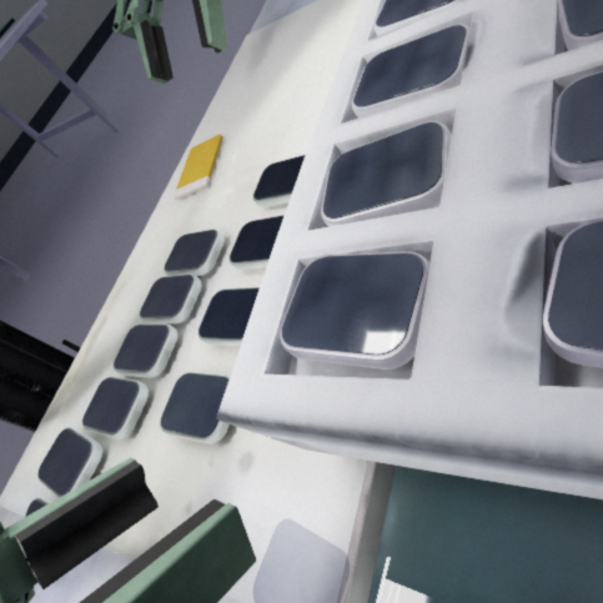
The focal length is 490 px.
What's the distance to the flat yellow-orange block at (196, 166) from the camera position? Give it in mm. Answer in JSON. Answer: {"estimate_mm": 438}
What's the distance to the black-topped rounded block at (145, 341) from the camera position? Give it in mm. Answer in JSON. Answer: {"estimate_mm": 324}
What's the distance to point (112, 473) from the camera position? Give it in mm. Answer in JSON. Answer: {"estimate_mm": 204}
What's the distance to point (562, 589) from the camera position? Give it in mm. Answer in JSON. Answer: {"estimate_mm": 139}
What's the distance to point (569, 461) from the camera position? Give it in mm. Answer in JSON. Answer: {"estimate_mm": 96}
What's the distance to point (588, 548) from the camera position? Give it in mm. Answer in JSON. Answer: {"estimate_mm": 141}
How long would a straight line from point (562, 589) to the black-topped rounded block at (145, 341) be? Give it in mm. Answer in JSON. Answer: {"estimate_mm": 264}
